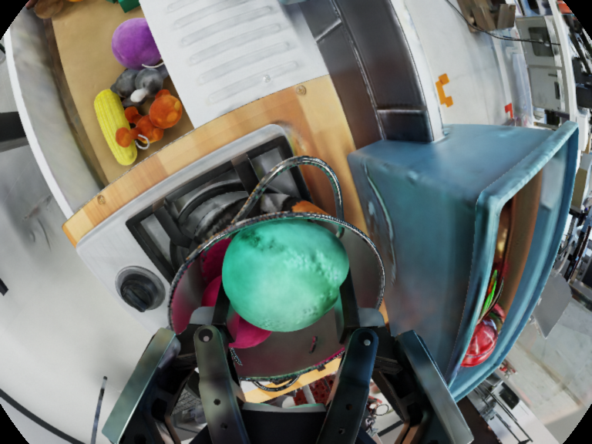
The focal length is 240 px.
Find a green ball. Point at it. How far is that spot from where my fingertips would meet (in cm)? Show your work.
Where the fingertips would meet: pixel (287, 273), depth ≈ 13.3 cm
Green ball: pixel (264, 290), depth ≈ 9.3 cm
Ahead = object depth - fingertip depth = 9.3 - 13.3 = -4.0 cm
Right of the fingertips ≈ -0.8 cm
Down from the fingertips ≈ -0.2 cm
Total distance = √(ahead² + right² + down²) = √((-4.0)² + (-0.8)² + (-0.2)²) = 4.1 cm
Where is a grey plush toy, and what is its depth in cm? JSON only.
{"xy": [132, 89], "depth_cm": 18.1}
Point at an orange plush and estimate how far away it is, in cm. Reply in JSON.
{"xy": [162, 114], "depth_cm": 18.8}
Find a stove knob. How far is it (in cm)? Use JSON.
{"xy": [139, 292], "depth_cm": 16.7}
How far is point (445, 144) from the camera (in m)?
0.099
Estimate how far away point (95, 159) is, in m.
0.215
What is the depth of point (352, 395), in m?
0.065
